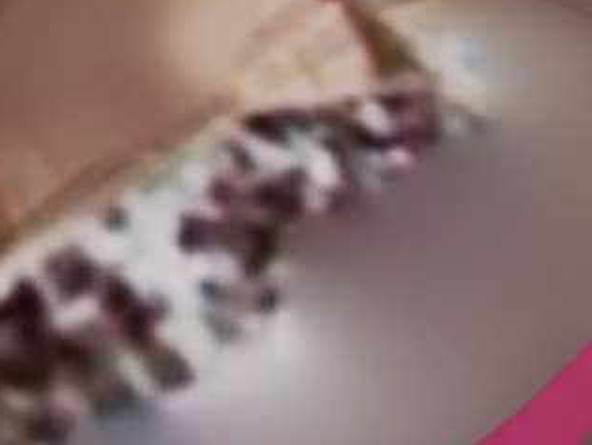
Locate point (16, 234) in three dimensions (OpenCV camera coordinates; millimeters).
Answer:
(-80, 3, 591)

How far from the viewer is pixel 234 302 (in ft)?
1.86

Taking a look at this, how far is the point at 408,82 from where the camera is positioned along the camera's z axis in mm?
626

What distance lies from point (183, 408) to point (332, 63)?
5.61 inches

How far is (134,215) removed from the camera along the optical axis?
1.950 ft

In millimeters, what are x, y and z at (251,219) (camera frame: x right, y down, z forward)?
(-13, -1, 590)

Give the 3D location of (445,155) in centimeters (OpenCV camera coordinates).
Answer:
(4.3, -1.9, 60.1)

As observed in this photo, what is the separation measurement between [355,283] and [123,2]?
0.15 meters

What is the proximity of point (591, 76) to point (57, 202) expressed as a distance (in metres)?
0.16

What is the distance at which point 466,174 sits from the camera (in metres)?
0.59

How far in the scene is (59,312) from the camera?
56.8cm

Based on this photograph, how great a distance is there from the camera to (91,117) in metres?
0.63

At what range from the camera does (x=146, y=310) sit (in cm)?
56.7

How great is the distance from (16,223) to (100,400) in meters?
0.08

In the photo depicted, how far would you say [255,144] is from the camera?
24.10 inches

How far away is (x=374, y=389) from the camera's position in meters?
0.54
